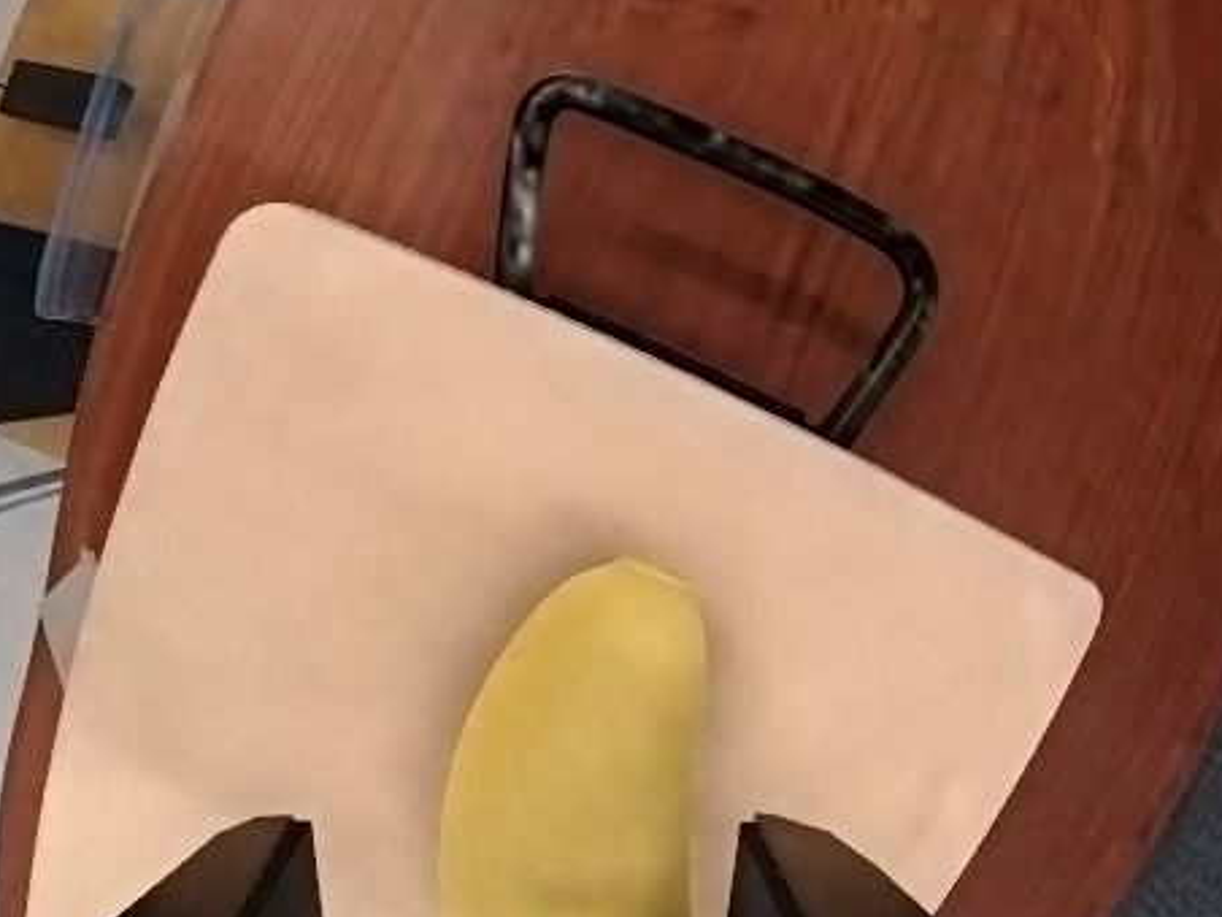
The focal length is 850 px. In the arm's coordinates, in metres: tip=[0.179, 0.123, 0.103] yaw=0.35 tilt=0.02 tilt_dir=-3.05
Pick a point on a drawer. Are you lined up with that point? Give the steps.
Drawer: at (520, 177)
Going straight down, the gripper lands at: (523, 814)
Offset right in the image ≈ -0.001 m
Offset up in the image ≈ 0.103 m
Image right, in the arm's axes = (cos(yaw), sin(yaw)) = (cos(0.35), sin(0.35)) = (0.939, 0.343)
Image up, in the arm's axes = (-sin(yaw), cos(yaw)) = (-0.343, 0.939)
Move = offset right × image right + offset up × image up = -0.001 × (0.939, 0.343) + 0.103 × (-0.343, 0.939) = (-0.036, 0.096) m
New position = tip + move = (0.179, 0.123) + (-0.036, 0.096) = (0.143, 0.219) m
Distance to move = √((-0.036)² + 0.096²) = 0.103 m
Lined up (within 0.02 m)? 0.103 ≥ 0.02, so no
